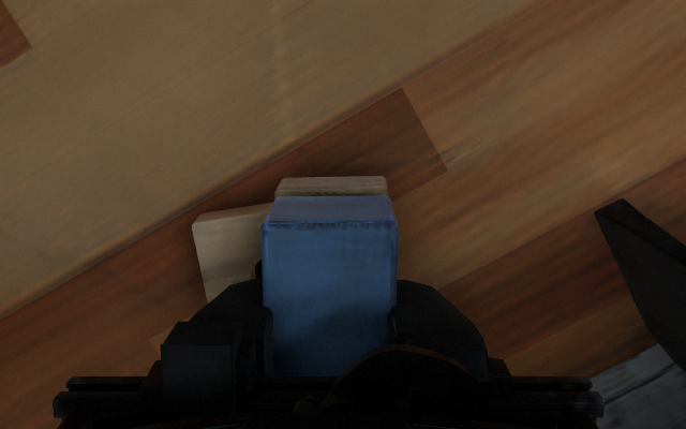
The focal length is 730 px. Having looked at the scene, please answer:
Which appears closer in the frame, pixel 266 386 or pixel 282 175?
pixel 266 386

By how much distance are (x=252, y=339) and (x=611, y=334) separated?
0.131 m

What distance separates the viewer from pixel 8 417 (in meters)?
0.233

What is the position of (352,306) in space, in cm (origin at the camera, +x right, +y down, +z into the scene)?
(0.2, 2.0, 15.6)

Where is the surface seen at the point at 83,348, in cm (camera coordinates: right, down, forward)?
(-8.1, 4.1, 22.7)

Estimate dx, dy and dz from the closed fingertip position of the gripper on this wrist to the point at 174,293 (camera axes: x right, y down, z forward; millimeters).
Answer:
(-49, -3, 43)

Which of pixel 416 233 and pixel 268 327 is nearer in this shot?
pixel 268 327

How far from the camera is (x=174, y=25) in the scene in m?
0.204

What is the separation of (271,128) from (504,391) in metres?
0.107

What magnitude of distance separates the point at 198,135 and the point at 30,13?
0.057 m

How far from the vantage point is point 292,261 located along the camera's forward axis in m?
0.154

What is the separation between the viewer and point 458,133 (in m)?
0.210

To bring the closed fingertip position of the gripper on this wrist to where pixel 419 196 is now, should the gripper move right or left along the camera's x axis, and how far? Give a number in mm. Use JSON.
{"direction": "right", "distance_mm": 25}

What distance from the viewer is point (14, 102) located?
0.209 metres

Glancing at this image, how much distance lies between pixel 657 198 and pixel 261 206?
0.116m

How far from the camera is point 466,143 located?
0.692 feet

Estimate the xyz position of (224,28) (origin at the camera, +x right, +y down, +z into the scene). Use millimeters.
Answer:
(-33, -52, 204)

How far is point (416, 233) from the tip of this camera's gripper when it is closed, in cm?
5.0

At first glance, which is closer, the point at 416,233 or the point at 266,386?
the point at 266,386

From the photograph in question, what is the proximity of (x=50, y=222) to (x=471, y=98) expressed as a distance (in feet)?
0.422

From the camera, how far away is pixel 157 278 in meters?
0.221

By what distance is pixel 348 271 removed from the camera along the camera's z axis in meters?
0.154

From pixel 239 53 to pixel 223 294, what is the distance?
2.96 inches

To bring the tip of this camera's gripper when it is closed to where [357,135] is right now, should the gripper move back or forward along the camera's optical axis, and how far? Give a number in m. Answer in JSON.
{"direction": "forward", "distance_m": 0.031}

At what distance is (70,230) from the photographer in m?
0.218
